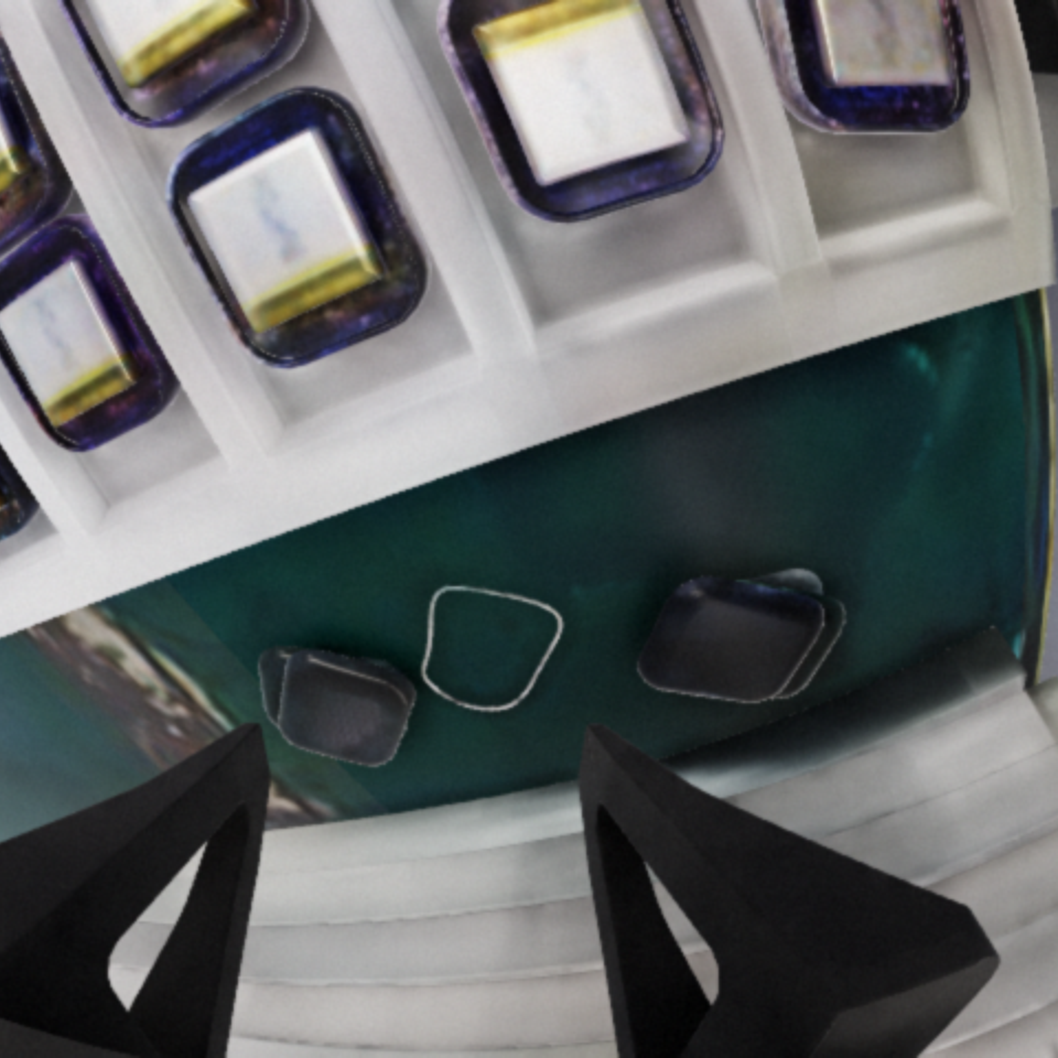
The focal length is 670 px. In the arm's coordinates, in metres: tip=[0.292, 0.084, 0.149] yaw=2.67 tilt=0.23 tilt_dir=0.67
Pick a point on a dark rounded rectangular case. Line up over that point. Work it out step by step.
Dark rounded rectangular case: pixel (325, 234)
Where the gripper would land: (453, 549)
Gap right in the image ≈ -0.020 m
Gap up in the image ≈ 0.079 m
Image right, in the arm's axes = (cos(yaw), sin(yaw)) = (cos(2.67), sin(2.67)) = (-0.891, 0.454)
Image up, in the arm's axes = (-sin(yaw), cos(yaw)) = (-0.454, -0.891)
Move = gap right × image right + gap up × image up = -0.020 × (-0.891, 0.454) + 0.079 × (-0.454, -0.891) = (-0.018, -0.079) m
Target = tip + move = (0.292, 0.084) + (-0.018, -0.079) = (0.274, 0.005) m
Distance to move = √((-0.018)² + (-0.079)²) = 0.081 m
Lined up already (within 0.02 m)? 0.081 ≥ 0.02, so no
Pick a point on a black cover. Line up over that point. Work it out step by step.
Black cover: pixel (695, 633)
Where the gripper would land: (453, 549)
Gap right in the image ≈ 0.061 m
Gap up in the image ≈ -0.012 m
Image right, in the arm's axes = (cos(yaw), sin(yaw)) = (cos(2.67), sin(2.67)) = (-0.891, 0.454)
Image up, in the arm's axes = (-sin(yaw), cos(yaw)) = (-0.454, -0.891)
Move = gap right × image right + gap up × image up = 0.061 × (-0.891, 0.454) + (-0.012) × (-0.454, -0.891) = (-0.049, 0.038) m
Target = tip + move = (0.292, 0.084) + (-0.049, 0.038) = (0.243, 0.122) m
Distance to move = √((-0.049)² + 0.038²) = 0.062 m
Lined up already (within 0.02 m)? 0.062 ≥ 0.02, so no
